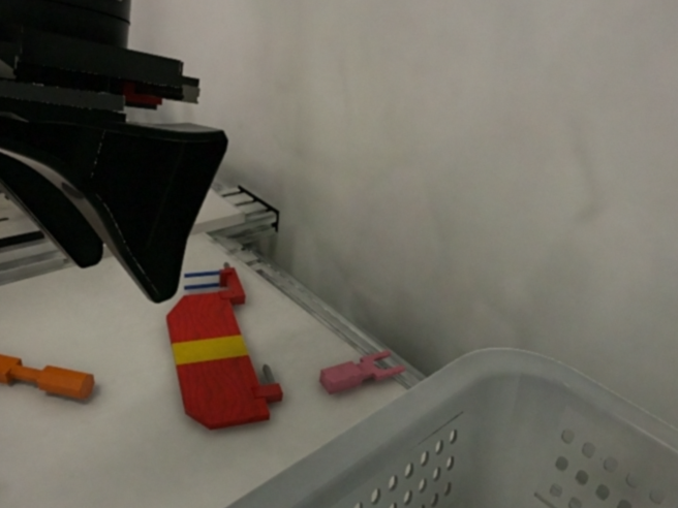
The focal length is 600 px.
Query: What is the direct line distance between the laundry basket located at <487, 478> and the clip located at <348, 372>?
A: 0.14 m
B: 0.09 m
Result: A
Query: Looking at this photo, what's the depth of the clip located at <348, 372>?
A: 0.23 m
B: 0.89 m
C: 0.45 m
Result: C
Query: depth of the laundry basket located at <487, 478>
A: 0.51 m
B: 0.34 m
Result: B
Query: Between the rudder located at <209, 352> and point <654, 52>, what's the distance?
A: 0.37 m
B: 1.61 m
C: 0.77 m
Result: A
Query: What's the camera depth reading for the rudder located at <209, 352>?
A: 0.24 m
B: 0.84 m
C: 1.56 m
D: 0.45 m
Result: D
